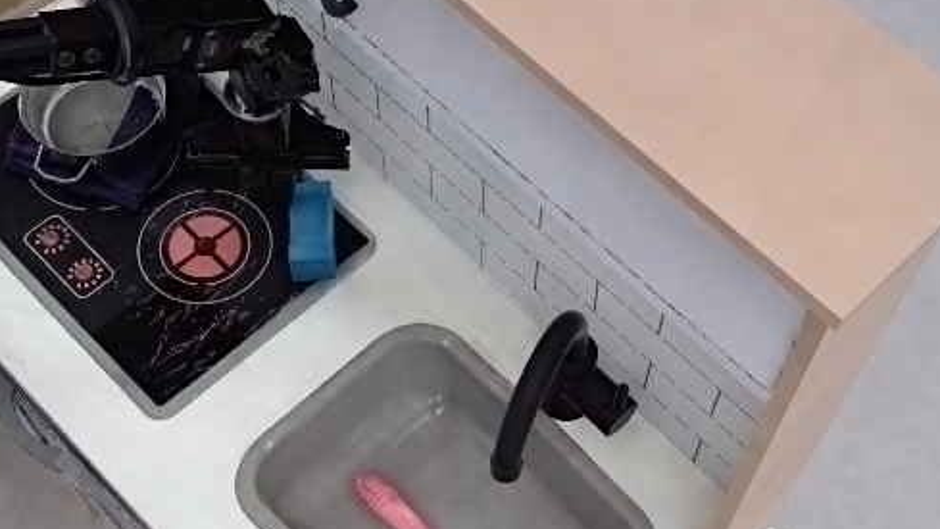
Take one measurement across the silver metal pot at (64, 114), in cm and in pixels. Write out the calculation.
Physical size ≈ 8.9 cm
Edge pixels: (30, 134), (163, 125)
Size in pixels = √((163 - 30)² + (134 - 125)²) = 133 px
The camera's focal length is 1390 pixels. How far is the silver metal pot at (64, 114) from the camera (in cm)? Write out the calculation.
Distance from the camera = focal length · physical size / size in pixels = 1390 · 8.9 / 133 = 93.0 cm
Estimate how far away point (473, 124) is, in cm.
64.5
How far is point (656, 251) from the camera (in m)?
0.591
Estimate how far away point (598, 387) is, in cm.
86.3
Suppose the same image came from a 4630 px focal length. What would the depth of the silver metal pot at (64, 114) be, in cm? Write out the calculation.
Distance from the camera = focal length · physical size / size in pixels = 4630 · 8.9 / 133 = 309.8 cm
